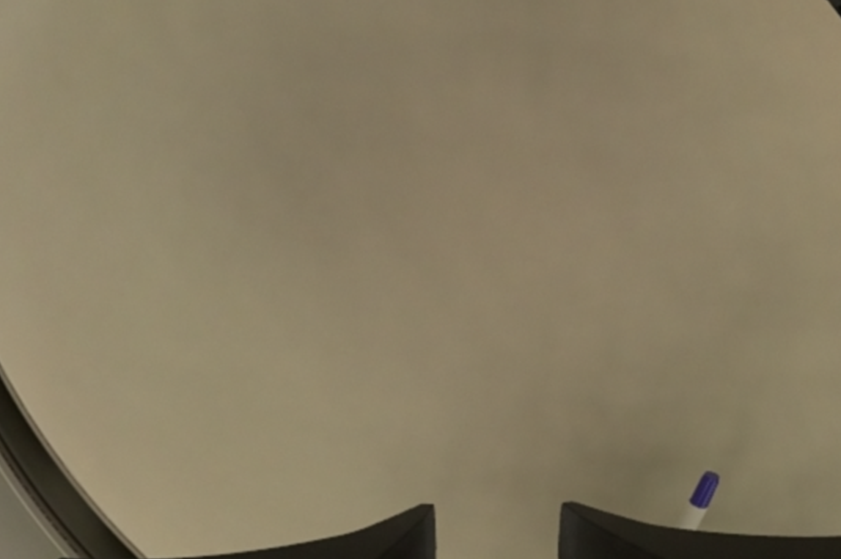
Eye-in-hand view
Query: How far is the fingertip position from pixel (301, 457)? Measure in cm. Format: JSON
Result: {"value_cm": 16.3}
